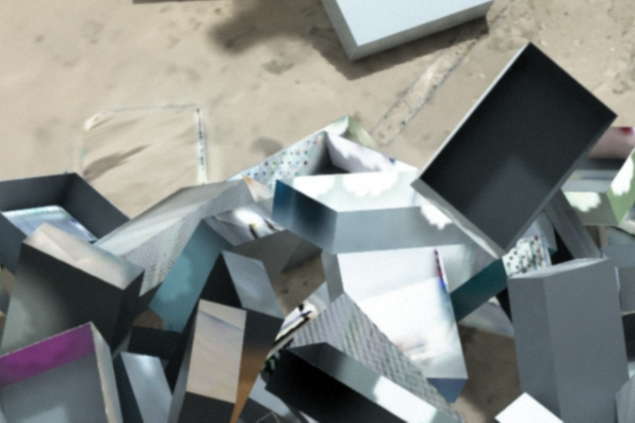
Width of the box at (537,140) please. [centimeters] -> around 14 cm
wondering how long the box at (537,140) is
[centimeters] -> around 21 cm
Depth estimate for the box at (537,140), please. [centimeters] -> around 339 cm
